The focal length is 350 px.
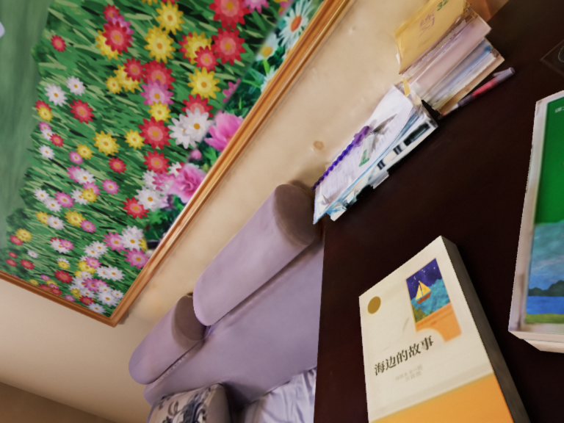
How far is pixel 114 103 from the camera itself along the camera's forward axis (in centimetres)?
94.0

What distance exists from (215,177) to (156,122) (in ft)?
0.731

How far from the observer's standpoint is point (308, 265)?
1.026 metres

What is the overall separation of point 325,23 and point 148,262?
3.443 ft

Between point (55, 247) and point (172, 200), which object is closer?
point (172, 200)

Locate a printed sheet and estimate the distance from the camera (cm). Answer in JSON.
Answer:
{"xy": [386, 136], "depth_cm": 73.6}

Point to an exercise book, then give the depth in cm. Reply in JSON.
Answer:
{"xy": [430, 26], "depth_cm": 62.7}

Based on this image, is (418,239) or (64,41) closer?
(418,239)

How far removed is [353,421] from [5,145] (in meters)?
1.231

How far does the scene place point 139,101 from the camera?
0.929 metres

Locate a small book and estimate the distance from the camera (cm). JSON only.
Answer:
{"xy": [472, 72], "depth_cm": 60.8}

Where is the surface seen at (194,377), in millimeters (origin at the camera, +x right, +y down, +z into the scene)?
(-388, 739, 1553)

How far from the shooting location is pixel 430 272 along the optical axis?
1.440ft

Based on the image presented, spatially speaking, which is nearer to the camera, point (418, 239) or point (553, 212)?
point (553, 212)

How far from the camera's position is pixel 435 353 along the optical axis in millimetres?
375

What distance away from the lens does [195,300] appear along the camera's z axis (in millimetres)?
1270

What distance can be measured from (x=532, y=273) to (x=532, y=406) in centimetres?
11.3

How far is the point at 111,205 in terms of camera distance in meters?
1.186

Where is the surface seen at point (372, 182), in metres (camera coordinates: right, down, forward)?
(0.187, -0.060, 0.720)

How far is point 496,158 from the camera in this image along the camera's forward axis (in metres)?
0.487
